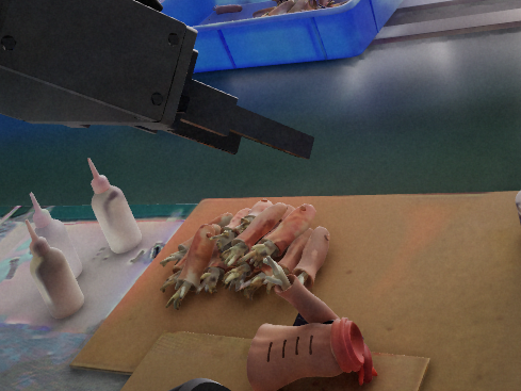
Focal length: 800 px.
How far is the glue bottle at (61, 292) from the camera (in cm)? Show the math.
True span ≈ 6.2 cm
Opposite edges: (42, 255), (72, 314)
Span in the image = √((72 - 42)² + (314 - 255)²) = 66 px
Distance from the camera = focal length × true span / span in the image = 800 × 6.2 / 66 = 75.2 cm
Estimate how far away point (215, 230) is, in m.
0.736
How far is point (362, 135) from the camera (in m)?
0.890
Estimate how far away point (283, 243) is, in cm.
67.1
